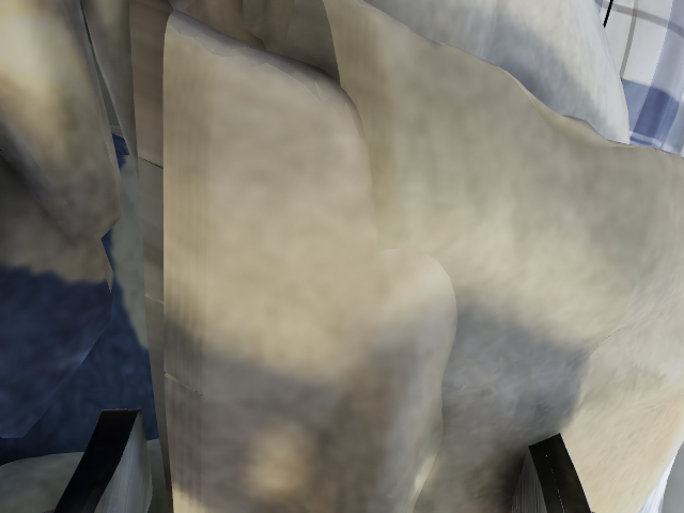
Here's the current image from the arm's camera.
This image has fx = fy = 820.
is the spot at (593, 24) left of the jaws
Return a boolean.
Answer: False
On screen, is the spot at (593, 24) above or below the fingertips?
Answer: Above.
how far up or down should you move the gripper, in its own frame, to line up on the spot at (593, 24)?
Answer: Up by 6.5 cm.
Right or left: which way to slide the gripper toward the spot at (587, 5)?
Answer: Right.
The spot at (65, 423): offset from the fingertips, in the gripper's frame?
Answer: Left by 6.0 cm / down by 1.6 cm / forward by 2.3 cm.
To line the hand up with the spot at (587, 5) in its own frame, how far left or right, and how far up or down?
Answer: Right by 6.0 cm / up by 7.0 cm.
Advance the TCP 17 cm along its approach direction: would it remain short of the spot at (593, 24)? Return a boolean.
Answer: False
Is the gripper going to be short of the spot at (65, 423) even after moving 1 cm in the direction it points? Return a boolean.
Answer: True
